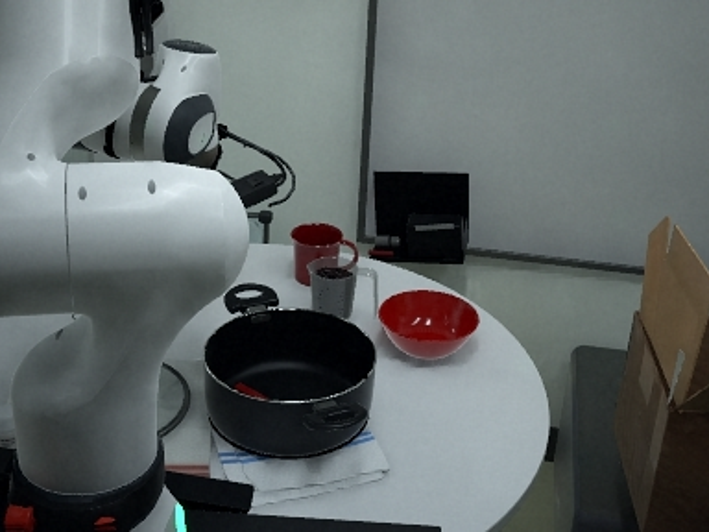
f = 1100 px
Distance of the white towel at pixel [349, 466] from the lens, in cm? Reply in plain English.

The camera depth at the white towel at pixel [349, 466] is 148cm.

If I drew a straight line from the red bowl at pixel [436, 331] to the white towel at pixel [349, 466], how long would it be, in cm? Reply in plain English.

distance from the red bowl at pixel [436, 331] to the white towel at pixel [349, 466] is roughly 38cm

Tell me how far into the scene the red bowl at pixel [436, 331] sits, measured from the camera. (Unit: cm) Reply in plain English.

The camera depth at the red bowl at pixel [436, 331] is 180cm.

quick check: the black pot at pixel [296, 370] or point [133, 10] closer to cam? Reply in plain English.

Between point [133, 10] and the black pot at pixel [296, 370], the nearer to the camera turns out to be point [133, 10].

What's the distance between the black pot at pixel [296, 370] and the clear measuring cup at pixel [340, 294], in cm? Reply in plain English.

The black pot at pixel [296, 370] and the clear measuring cup at pixel [340, 294] sit about 17cm from each other.

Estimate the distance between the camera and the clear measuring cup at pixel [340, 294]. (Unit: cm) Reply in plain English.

As far as I can tell, the clear measuring cup at pixel [340, 294] is 178cm from the camera.

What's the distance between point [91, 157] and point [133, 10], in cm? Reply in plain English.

The distance separating point [91, 157] and point [133, 10] is roughly 151cm.

